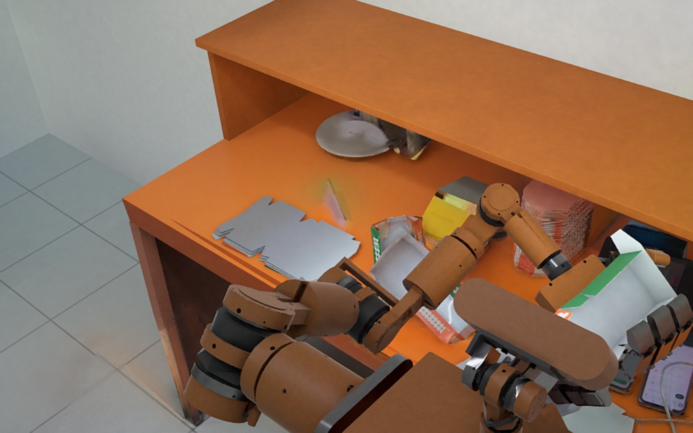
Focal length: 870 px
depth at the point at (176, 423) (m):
2.73
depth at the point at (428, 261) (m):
1.43
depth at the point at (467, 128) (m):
1.77
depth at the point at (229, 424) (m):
2.71
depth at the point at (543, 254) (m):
1.39
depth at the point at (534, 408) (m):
0.77
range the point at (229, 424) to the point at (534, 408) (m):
2.07
